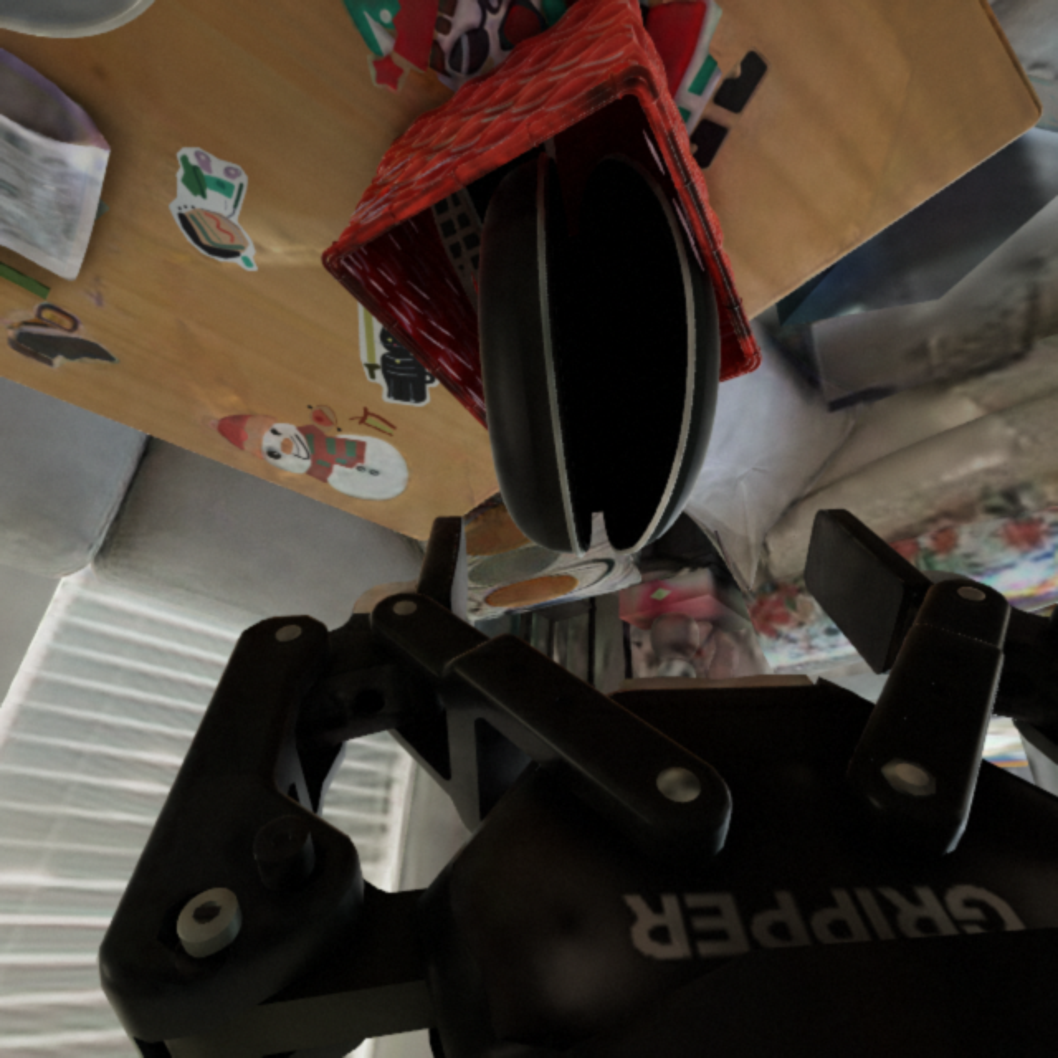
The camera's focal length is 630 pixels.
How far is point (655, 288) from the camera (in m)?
0.28
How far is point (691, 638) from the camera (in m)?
1.61
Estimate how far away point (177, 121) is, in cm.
27.7
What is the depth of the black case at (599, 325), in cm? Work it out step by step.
Actual span ≈ 14.6 cm
Edge pixels: (599, 160), (599, 512)
Span in the image = 512 - 160 = 352 px
Depth = focal length × actual span / span in the image = 630 × 14.6 / 352 = 26.1 cm
